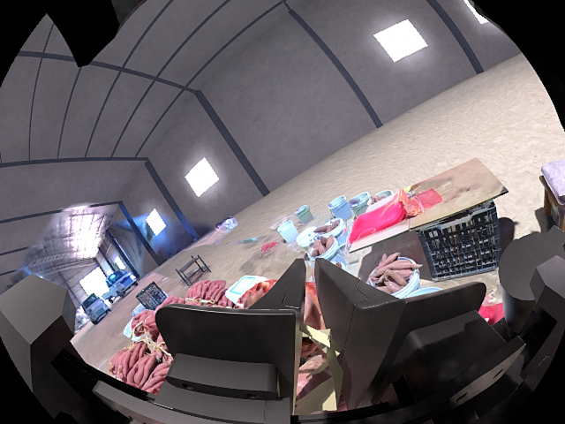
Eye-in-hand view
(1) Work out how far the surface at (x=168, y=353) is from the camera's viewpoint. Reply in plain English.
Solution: It's 1102 millimeters away.
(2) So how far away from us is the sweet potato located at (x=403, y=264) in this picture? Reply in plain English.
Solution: 658 millimeters from the camera.
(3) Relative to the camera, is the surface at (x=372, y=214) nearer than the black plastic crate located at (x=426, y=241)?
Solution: nope
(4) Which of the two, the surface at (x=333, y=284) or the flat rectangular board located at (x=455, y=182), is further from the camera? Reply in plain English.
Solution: I'd go with the flat rectangular board located at (x=455, y=182).
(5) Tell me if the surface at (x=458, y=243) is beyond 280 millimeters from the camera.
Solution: yep
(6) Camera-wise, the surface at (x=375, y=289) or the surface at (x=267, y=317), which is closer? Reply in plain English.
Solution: The surface at (x=267, y=317).
